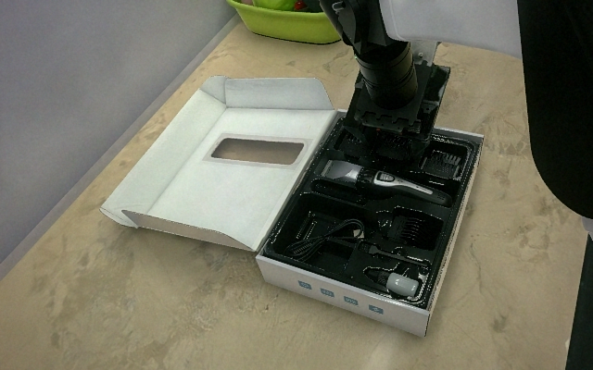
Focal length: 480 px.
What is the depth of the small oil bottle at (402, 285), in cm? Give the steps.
Real size ≈ 3.1 cm
Edge pixels: (388, 280), (415, 290)
Size in pixels = sqrt((415 - 388)^2 + (290 - 280)^2) = 29 px
Depth = focal length * real size / size in pixels = 480 * 3.1 / 29 = 51.3 cm
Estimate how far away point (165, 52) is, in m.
0.88
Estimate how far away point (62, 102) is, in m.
0.72
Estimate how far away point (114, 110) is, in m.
0.81
